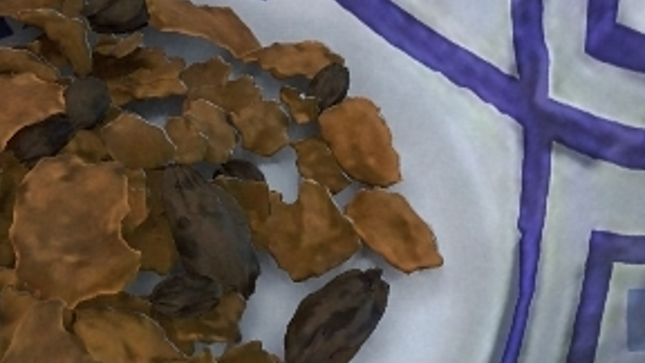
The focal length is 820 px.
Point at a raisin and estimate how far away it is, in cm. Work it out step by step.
Pixel: (204, 236)
Opposite edges: (190, 166), (230, 293)
Size in pixels = sqrt((230 - 190)^2 + (293 - 166)^2) = 133 px
Physical size ≈ 2.1 cm
Distance from the camera = focal length * physical size / size in pixels = 820 * 2.1 / 133 = 12.9 cm
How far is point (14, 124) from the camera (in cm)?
12.5
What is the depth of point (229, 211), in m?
0.122
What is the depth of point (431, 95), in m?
0.142
